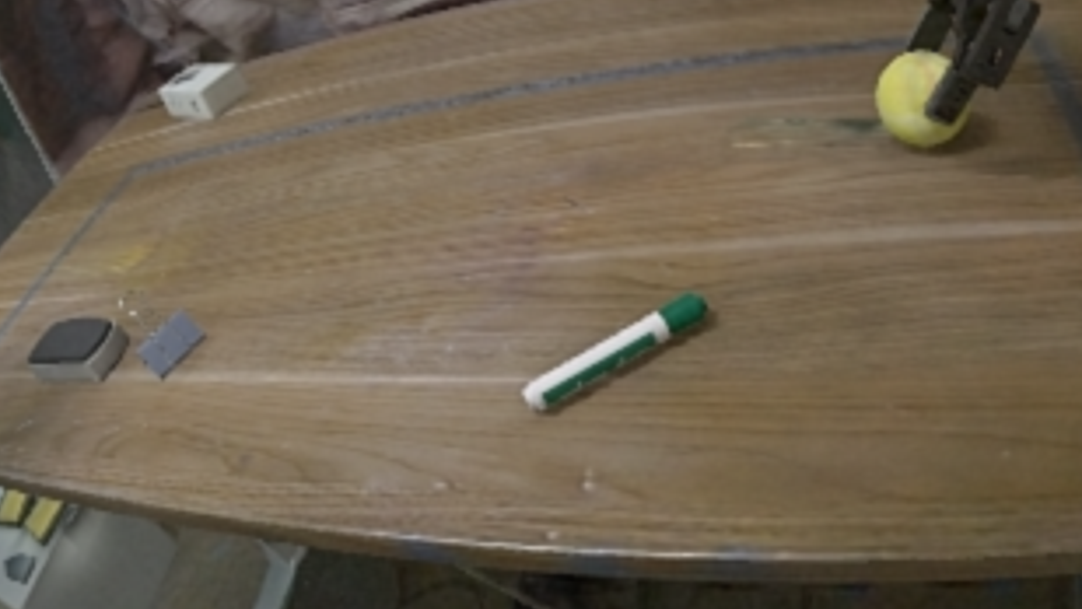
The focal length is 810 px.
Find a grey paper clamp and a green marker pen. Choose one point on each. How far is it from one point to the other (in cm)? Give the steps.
Grey paper clamp: at (162, 344), depth: about 55.9 cm
Green marker pen: at (660, 323), depth: about 45.3 cm
Gap in the image plane: about 38.4 cm
Depth gap = 55.9 - 45.3 = 10.6 cm
Distance = sqrt(gap in the image plane^2 + depth gap^2) = sqrt(38.4^2 + 10.6^2) = 39.8 cm
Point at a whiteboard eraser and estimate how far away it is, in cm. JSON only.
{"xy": [85, 362], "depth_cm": 56.3}
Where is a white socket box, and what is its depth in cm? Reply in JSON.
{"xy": [211, 78], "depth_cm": 92.0}
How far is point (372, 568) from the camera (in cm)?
136.5
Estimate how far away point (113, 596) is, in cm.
136.0
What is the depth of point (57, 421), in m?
0.553
